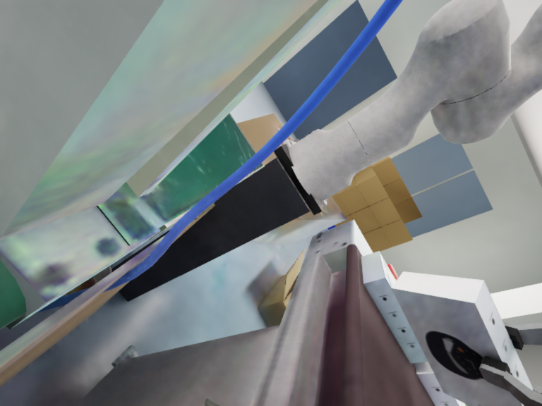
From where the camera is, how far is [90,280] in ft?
1.038

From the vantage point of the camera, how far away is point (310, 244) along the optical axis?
54.1cm

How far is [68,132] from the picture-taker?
0.060 m

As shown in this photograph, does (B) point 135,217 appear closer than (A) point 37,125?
No

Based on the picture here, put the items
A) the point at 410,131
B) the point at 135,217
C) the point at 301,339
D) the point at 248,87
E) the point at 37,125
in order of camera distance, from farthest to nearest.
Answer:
1. the point at 410,131
2. the point at 301,339
3. the point at 135,217
4. the point at 248,87
5. the point at 37,125

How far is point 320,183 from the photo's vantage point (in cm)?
46.1

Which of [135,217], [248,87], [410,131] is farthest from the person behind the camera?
[410,131]

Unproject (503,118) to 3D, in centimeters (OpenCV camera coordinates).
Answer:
(40.8, -14.8, 37.4)

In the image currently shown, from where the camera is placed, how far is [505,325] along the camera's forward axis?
0.223 metres

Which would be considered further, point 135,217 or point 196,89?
point 135,217

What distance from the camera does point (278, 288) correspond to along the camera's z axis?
5.022 ft

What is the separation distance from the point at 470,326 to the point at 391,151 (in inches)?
12.22

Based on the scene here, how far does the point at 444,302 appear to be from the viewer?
0.216m

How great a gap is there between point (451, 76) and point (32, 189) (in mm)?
480

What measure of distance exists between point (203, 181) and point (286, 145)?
0.993ft

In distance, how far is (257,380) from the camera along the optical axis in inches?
11.70

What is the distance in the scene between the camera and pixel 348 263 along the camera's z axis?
361mm

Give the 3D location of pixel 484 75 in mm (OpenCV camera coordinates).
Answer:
(325, -194, 324)

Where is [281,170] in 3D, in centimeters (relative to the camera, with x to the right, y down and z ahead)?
(2.4, -7.0, 46.2)

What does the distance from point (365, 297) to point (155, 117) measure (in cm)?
34.5

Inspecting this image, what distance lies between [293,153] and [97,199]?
398 millimetres

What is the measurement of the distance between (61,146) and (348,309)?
301mm

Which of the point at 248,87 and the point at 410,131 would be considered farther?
the point at 410,131
